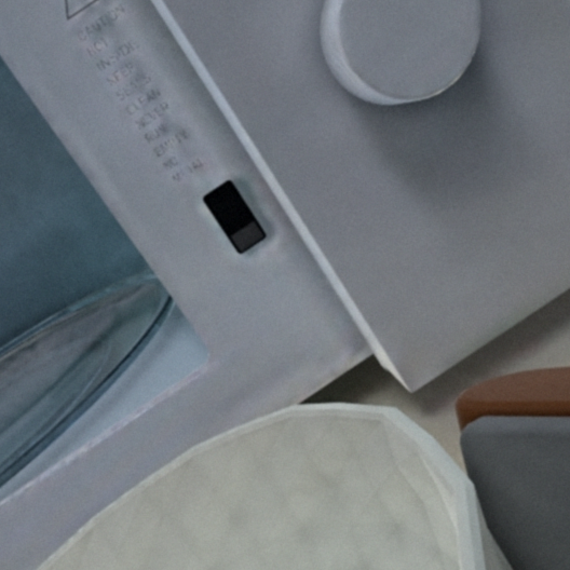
Q1. Which of the spot at (53,139) or the glass turntable plate at (34,412) is the shorter distance from the camera?
A1. The glass turntable plate at (34,412)

Q2. Distance of the spot at (561,390) from the lens, in cm?
A2. 8.6 cm

Q3. Compute the depth of the spot at (155,229) in camera coordinates. Measure in cm.
A3. 24.8 cm

Q4. Find the difference in distance from the camera, the spot at (342,568) versus the spot at (548,381). Measure in cm.
A4. 2.8 cm

Q5. please estimate depth for the spot at (198,243)
Measure in cm.
A5. 25.2 cm

Q6. For this image, determine the depth of the spot at (165,479). Measure in cm.
A6. 13.0 cm

Q7. distance the spot at (165,479) and the glass turntable plate at (34,412)
Measure in cm.
A7. 18.6 cm

